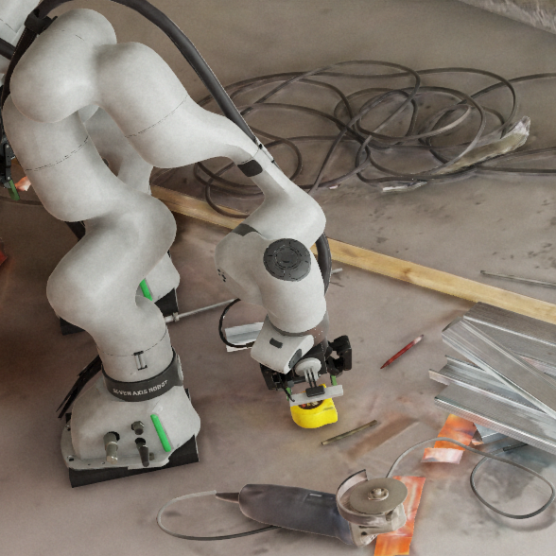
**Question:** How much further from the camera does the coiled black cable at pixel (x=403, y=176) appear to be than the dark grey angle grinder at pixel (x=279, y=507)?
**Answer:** About 0.76m

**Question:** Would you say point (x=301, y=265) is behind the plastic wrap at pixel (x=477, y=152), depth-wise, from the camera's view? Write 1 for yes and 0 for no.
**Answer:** 0

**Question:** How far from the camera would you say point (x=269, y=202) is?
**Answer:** About 3.34m

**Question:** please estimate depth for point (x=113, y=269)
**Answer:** About 3.34m

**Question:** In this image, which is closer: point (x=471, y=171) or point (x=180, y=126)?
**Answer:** Point (x=180, y=126)

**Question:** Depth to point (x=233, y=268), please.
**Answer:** About 3.29m

